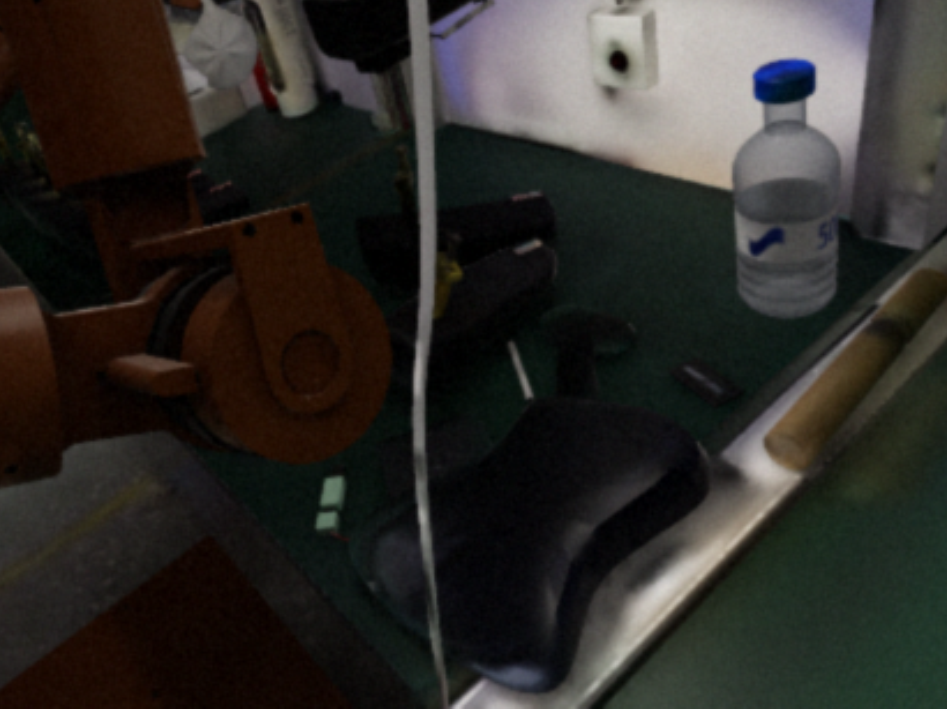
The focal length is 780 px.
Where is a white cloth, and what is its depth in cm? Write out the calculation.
Location: (211, 42)
Edges: (210, 87), (231, 14)
Span in pixels = sqrt((231 - 210)**2 + (87 - 14)**2) = 76 px
Real span ~ 8.2 cm
Distance = focal length * real span / span in pixels = 780 * 8.2 / 76 = 84.2 cm
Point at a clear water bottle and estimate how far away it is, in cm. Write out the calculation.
Location: (802, 248)
Edges: (786, 103), (786, 318)
Span in pixels = 318 - 103 = 215 px
Real span ~ 16.1 cm
Distance = focal length * real span / span in pixels = 780 * 16.1 / 215 = 58.4 cm
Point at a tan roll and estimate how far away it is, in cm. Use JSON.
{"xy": [791, 453], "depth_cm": 46.7}
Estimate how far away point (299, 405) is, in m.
0.276
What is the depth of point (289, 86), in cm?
122.8
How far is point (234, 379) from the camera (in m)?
0.267
